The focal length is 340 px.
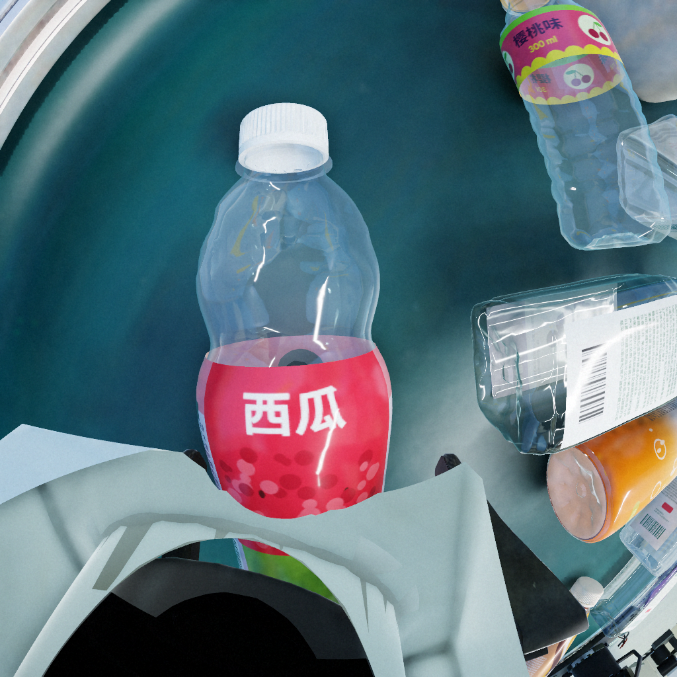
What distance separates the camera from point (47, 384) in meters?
0.144

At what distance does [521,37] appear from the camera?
8.6cm

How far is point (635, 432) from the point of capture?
0.119m

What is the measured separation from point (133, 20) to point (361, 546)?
211 mm

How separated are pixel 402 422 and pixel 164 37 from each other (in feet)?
0.757

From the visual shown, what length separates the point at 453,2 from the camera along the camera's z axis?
4.41 inches

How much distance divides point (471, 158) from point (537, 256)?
0.184 feet

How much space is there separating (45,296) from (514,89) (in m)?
0.273

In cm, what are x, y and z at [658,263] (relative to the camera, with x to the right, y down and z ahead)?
(20.3, -4.8, 14.1)

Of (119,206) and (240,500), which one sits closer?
(240,500)

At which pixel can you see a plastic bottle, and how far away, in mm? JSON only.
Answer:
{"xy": [284, 238], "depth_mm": 81}

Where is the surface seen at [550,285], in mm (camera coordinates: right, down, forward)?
(105, -26, 142)

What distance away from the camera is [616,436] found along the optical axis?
0.397 ft

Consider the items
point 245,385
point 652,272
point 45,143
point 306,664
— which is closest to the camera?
point 306,664

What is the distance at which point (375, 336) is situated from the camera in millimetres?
144

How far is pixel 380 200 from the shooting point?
134mm

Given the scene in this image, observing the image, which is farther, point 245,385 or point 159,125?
point 159,125

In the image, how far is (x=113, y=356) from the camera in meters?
0.142
